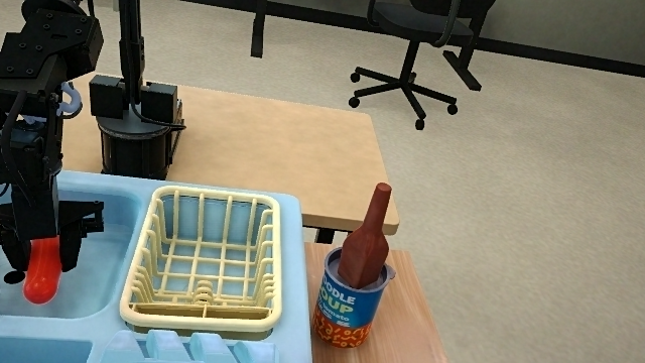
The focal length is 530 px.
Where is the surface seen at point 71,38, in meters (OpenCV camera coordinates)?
(-0.191, -0.108, 0.399)

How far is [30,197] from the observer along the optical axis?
0.387 metres

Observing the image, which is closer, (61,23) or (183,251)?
(61,23)

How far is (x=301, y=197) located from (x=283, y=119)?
0.255m

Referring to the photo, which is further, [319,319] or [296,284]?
[319,319]

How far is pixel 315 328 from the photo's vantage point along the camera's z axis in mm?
540

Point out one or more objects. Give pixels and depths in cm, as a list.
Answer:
- brown sauce bottle (371, 241): 48.1 cm
- yellow dish rack (150, 311): 42.8 cm
- blue can (336, 316): 51.1 cm

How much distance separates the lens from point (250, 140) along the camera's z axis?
2.994 ft

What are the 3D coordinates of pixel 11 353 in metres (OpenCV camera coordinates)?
(-0.229, 0.127, 0.388)

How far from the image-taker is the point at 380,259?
49.8cm

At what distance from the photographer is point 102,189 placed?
54.4cm

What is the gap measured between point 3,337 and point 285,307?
21.2cm

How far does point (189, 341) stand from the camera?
0.397m

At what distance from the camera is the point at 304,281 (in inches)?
19.04

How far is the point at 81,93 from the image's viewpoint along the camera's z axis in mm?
940

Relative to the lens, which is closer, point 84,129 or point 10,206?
point 10,206

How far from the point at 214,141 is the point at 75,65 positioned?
1.546 feet

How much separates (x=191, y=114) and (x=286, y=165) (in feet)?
0.720
